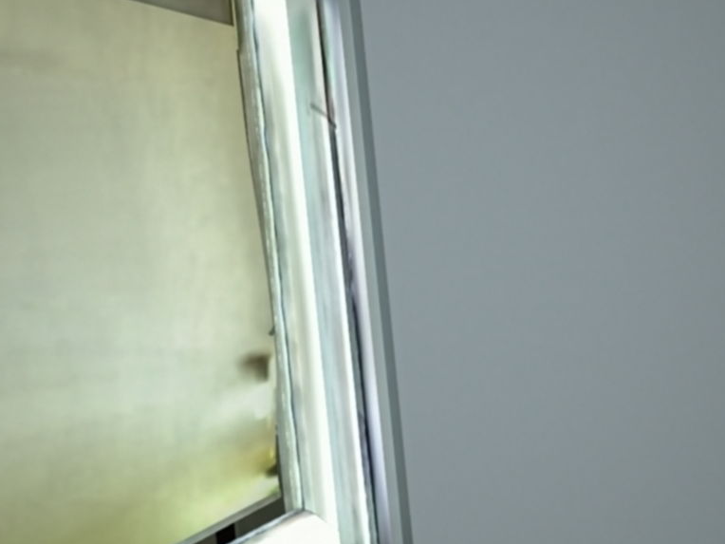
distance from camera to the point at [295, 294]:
75.6 centimetres
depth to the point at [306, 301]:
76.9 centimetres
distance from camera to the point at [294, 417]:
75.6 centimetres
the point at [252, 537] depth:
70.4 centimetres
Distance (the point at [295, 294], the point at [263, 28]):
28.6 centimetres
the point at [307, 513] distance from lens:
76.0 centimetres
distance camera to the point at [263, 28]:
73.9 centimetres
